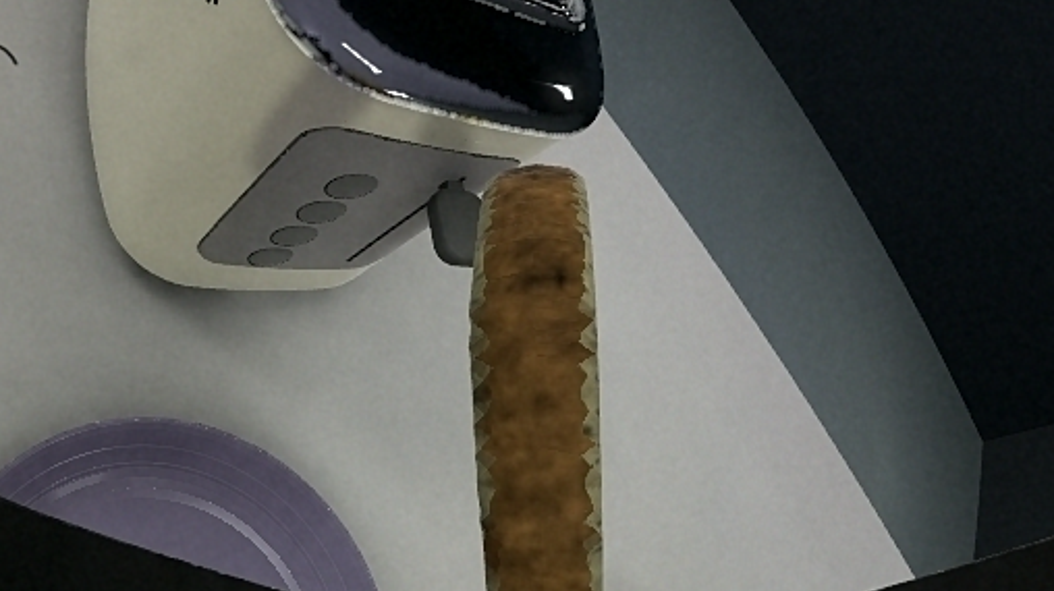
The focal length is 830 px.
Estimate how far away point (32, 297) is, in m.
0.28
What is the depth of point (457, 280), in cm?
45.6
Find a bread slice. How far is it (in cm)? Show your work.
Location: (521, 208)
Edges: (479, 517), (601, 511)
Size in the image = √((601 − 479)² + (517 − 511)²) = 122 px
True size ≈ 2.0 cm
Depth = focal length × true size / size in the image = 830 × 2.0 / 122 = 13.6 cm
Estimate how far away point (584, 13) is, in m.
0.28
